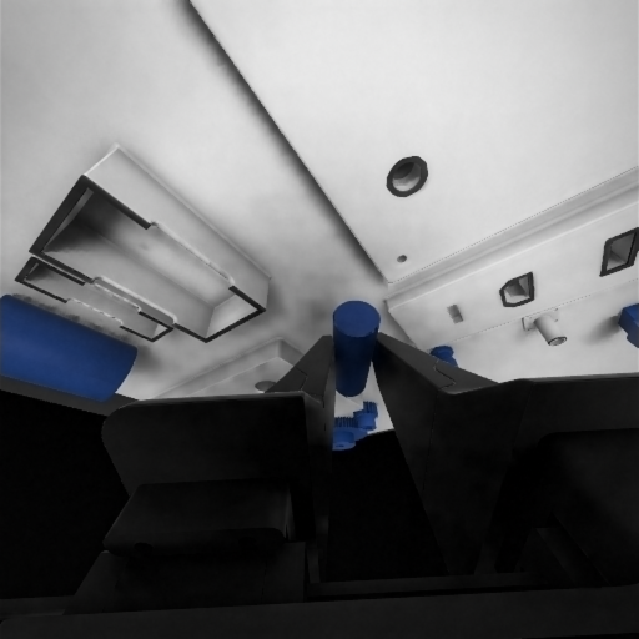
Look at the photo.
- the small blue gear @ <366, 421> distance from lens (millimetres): 234
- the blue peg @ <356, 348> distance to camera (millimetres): 92
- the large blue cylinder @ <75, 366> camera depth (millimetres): 127
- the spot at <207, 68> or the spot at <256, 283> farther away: spot at <256, 283>
